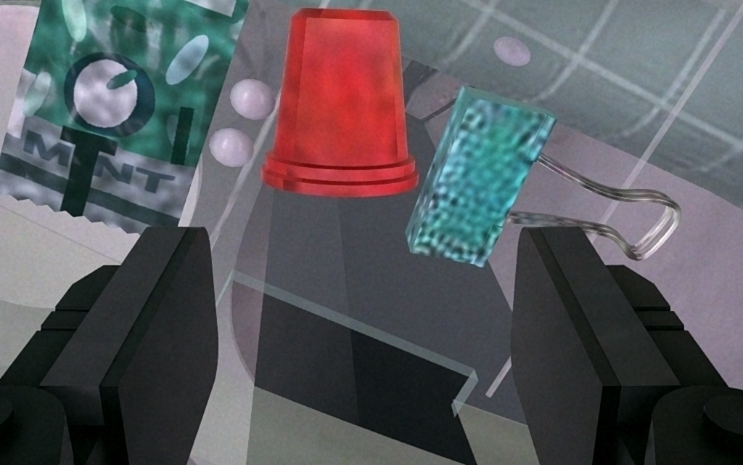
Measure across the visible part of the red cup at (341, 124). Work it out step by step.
True size ≈ 3.2 cm
Edge pixels: (339, 196), (346, 9)
Apparent size = √((346 - 339)² + (196 - 9)²) = 187 px
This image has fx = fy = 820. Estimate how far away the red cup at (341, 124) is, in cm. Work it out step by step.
Distance = focal length · true size / apparent size = 820 · 3.2 / 187 = 14.0 cm
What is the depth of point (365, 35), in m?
0.141
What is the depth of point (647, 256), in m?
0.180
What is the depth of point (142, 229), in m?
0.169
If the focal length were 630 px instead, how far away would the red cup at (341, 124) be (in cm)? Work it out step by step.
Distance = focal length · true size / apparent size = 630 · 3.2 / 187 = 10.8 cm
